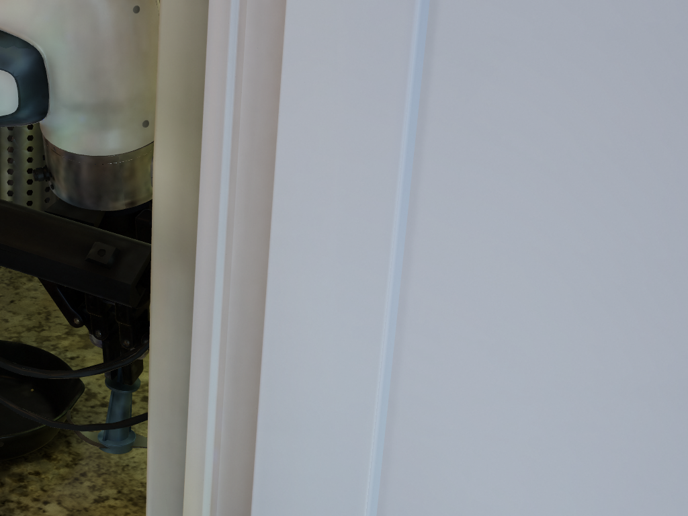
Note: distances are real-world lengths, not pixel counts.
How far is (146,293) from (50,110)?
0.572 feet

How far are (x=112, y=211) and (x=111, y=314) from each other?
0.429 feet

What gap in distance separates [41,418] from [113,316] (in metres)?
0.157

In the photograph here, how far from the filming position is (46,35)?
1302 millimetres

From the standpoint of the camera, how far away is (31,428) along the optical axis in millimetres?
1673

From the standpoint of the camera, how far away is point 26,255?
1348 millimetres

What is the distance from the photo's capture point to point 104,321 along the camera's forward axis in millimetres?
1480

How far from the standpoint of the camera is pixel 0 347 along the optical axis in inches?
68.44

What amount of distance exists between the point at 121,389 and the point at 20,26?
12.87 inches

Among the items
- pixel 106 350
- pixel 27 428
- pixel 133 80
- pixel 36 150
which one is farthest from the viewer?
pixel 36 150

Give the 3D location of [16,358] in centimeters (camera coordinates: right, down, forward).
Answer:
(-28.1, 8.6, 173.7)

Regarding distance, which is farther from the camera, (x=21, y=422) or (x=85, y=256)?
(x=21, y=422)

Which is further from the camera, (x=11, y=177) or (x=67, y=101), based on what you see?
(x=11, y=177)

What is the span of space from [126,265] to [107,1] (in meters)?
0.174

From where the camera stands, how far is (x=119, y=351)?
1.515m

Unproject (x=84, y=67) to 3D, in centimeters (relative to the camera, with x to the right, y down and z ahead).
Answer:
(-16.8, -12.3, 130.7)

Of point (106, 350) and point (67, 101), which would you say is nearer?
point (67, 101)

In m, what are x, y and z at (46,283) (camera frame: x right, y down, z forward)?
(-0.218, 0.018, 1.483)

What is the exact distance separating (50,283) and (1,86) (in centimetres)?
21.2

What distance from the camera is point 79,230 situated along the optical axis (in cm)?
135.3

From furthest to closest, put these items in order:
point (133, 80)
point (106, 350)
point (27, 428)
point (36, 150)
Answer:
point (36, 150) → point (27, 428) → point (106, 350) → point (133, 80)

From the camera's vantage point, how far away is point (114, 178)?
1361mm

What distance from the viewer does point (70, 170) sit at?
1362mm
